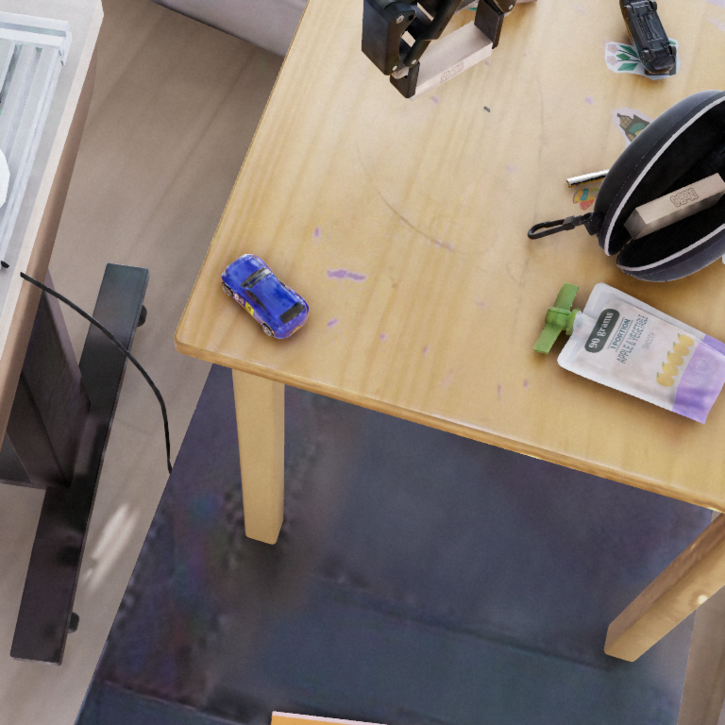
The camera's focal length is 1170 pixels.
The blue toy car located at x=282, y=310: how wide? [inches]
1.3 in

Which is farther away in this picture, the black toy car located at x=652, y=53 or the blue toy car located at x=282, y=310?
The black toy car

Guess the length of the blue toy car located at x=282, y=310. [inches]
2.6 in

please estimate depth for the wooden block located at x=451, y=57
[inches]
33.3 in

